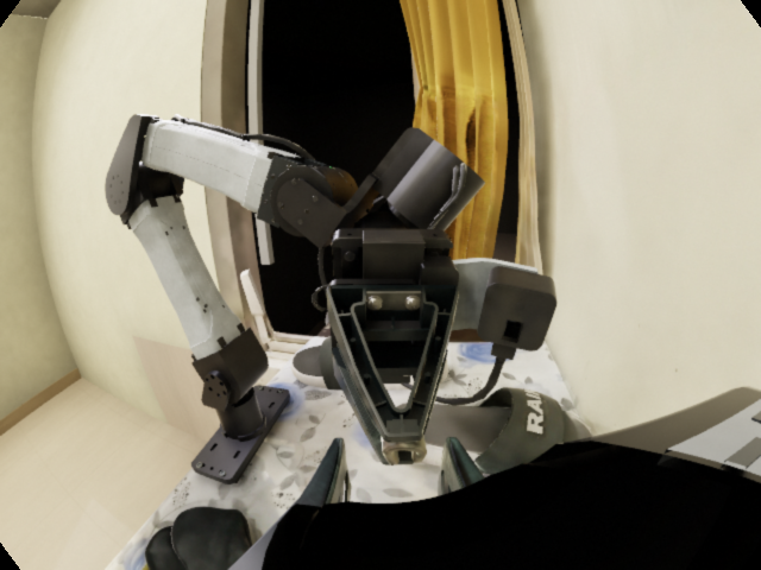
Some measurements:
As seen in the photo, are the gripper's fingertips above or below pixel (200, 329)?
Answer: Below.
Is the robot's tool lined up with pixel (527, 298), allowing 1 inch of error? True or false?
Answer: False.
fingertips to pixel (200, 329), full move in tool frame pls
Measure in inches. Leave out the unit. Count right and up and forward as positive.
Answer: -8.3, -3.3, 7.6
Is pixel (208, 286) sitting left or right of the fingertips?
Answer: left
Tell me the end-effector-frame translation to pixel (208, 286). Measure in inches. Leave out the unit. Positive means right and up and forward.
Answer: -8.2, -1.9, 9.1
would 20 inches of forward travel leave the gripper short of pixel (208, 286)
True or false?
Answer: False.
